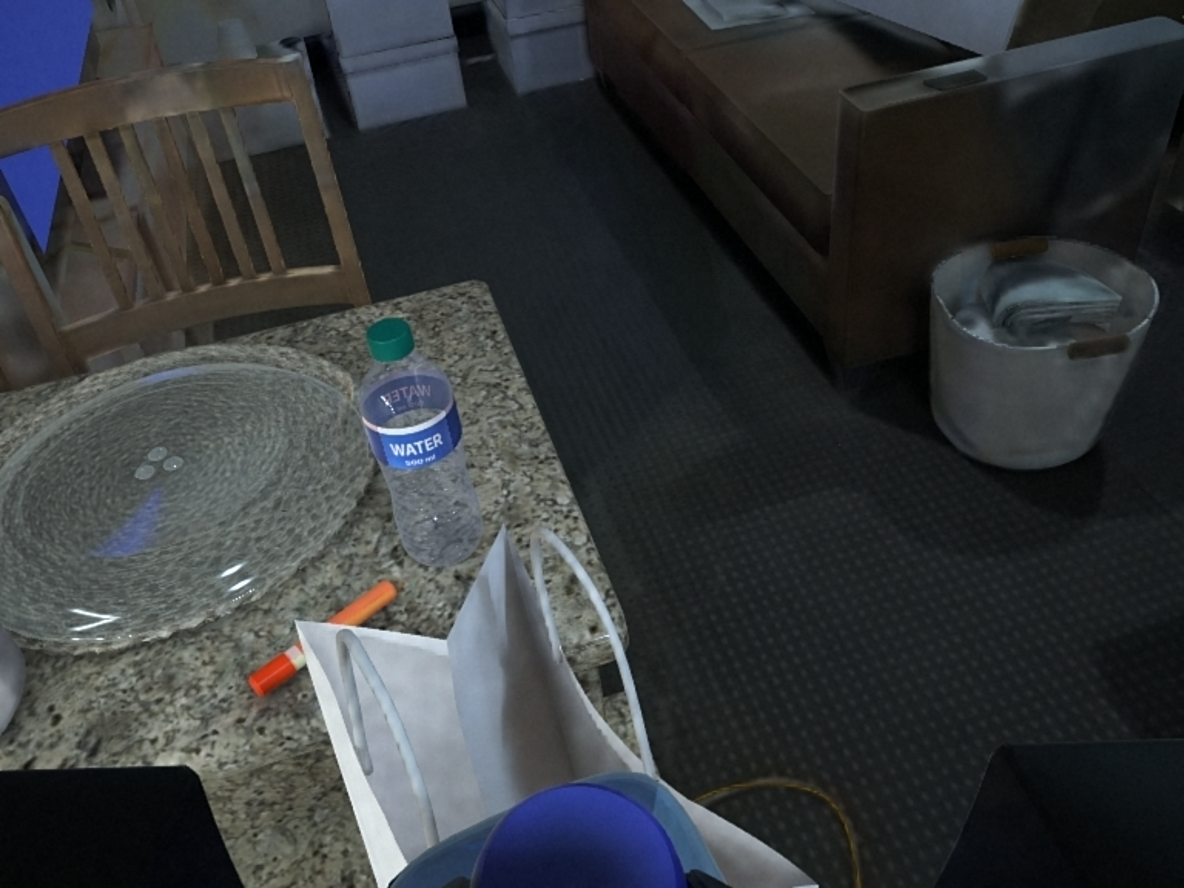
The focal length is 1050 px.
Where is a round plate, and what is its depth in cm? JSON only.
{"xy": [191, 464], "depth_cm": 86.7}
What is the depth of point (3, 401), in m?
1.015
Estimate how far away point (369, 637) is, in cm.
47.8
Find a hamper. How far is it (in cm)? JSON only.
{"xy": [1090, 353], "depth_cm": 191.2}
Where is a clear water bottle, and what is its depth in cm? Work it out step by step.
Pixel: (430, 478)
Edges: (382, 470), (463, 449)
Size in the image = sqrt((463 - 382)**2 + (470 - 449)**2) = 84 px
Real size ~ 5.9 cm
Depth = focal length * real size / size in the image = 1050 * 5.9 / 84 = 73.8 cm
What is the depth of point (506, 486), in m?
0.857
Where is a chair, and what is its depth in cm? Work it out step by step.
Pixel: (278, 285)
Edges: (135, 72), (196, 325)
Size in the image = sqrt((196 - 135)**2 + (325 - 72)**2) = 260 px
Real size ~ 36.3 cm
Depth = focal length * real size / size in the image = 1050 * 36.3 / 260 = 146.6 cm
